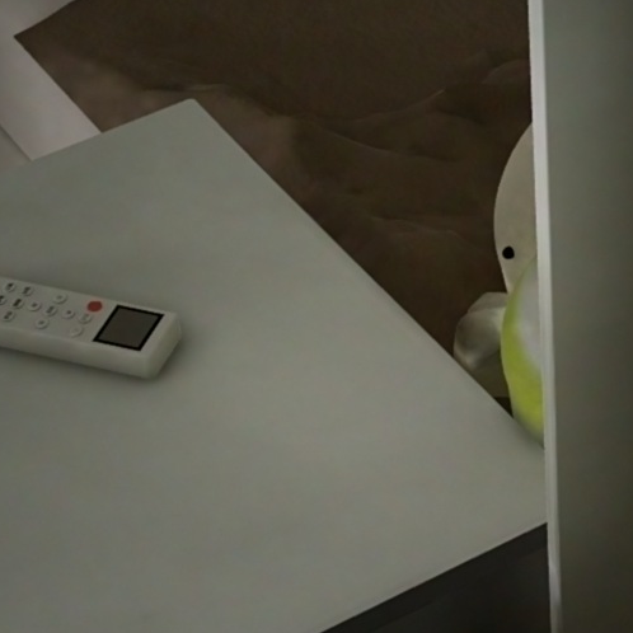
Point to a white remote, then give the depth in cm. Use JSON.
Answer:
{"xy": [125, 324], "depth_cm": 156.1}

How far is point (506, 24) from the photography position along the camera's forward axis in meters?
2.055

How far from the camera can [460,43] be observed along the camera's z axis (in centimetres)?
204.0

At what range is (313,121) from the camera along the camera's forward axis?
1.954m

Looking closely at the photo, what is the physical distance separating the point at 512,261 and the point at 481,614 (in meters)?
0.229

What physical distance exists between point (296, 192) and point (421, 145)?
125 millimetres

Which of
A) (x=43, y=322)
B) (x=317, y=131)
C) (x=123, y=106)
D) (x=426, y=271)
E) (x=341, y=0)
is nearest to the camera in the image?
(x=43, y=322)

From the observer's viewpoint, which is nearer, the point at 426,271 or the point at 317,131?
the point at 426,271

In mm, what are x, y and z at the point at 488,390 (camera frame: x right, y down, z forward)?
(102, 44, 1576)

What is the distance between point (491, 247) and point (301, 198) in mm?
139

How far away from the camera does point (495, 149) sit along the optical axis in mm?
1908

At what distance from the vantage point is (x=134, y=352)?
60.67 inches

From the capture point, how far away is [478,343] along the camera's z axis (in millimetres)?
1546

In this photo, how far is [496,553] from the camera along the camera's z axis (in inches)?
56.18

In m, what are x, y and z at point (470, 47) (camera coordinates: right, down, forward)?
(0.118, -0.205, 2.035)

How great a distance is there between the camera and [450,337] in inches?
66.71

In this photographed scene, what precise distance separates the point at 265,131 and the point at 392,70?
22.1 centimetres

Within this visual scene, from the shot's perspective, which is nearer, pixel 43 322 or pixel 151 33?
pixel 43 322
